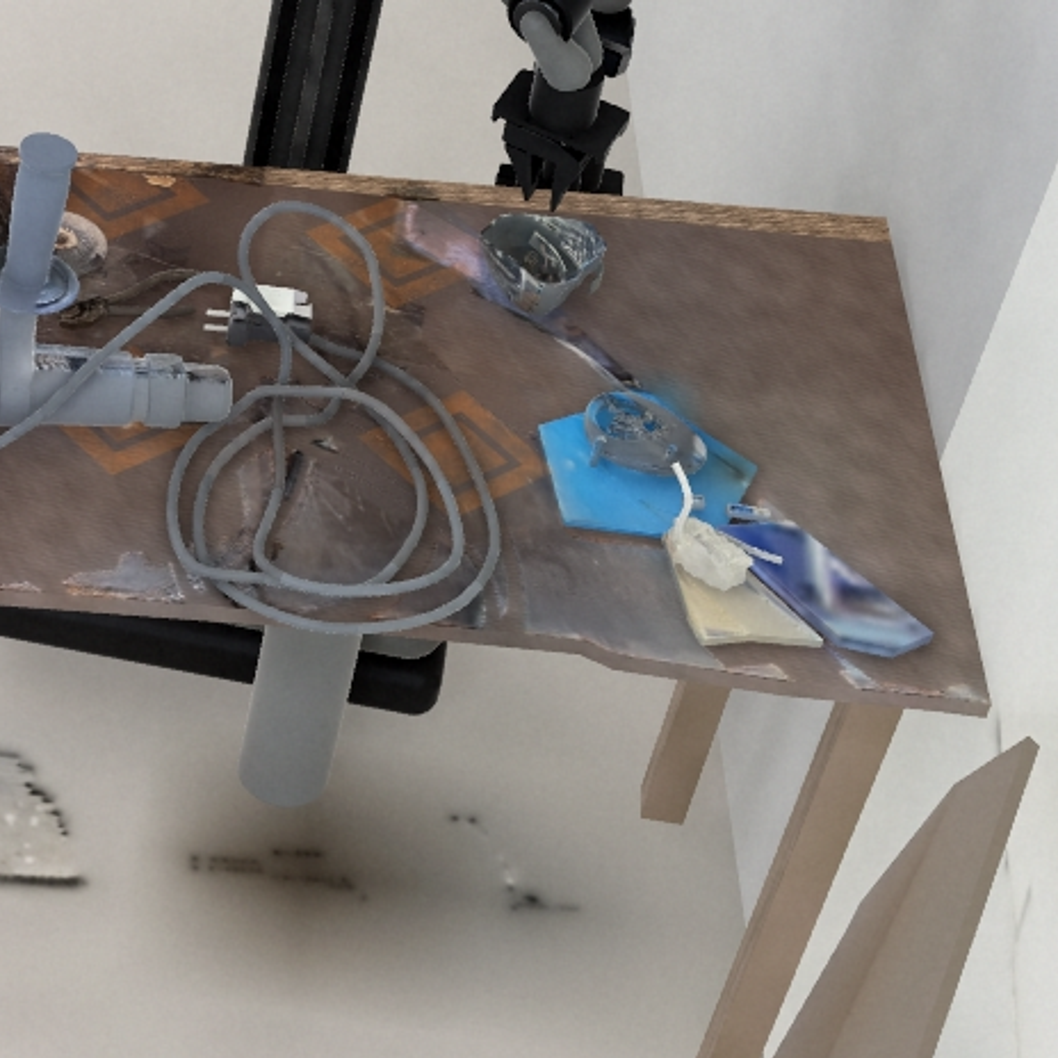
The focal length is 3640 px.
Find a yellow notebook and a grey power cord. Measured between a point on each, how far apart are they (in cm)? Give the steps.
Yellow notebook: pixel (737, 612), depth ≈ 293.6 cm
Grey power cord: pixel (267, 324), depth ≈ 302.8 cm
Gap in the image plane ≈ 45.4 cm
Depth gap = 302.8 - 293.6 = 9.2 cm
Straight-line distance = sqrt(gap in the image plane^2 + depth gap^2) = sqrt(45.4^2 + 9.2^2) = 46.3 cm
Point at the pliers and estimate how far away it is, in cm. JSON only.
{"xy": [178, 274], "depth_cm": 306.5}
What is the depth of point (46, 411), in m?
2.865
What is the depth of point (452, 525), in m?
2.916
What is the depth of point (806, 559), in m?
2.984
